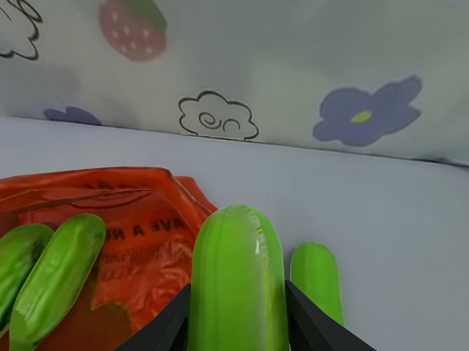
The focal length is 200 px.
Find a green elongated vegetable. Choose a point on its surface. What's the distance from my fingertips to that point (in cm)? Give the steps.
Where the fingertips would meet: pixel (237, 291), depth: about 11.0 cm
Green elongated vegetable: pixel (254, 305), depth: about 8.3 cm
Ahead = object depth - fingertip depth = 8.3 - 11.0 = -2.7 cm
Right of the fingertips: about 0.7 cm
Down from the fingertips: about -0.9 cm
Distance = sqrt(ahead^2 + right^2 + down^2) = sqrt((-2.7)^2 + 0.7^2 + (-0.9)^2) = 2.9 cm
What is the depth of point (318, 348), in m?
0.066
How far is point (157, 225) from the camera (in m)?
0.248
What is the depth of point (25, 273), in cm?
19.3
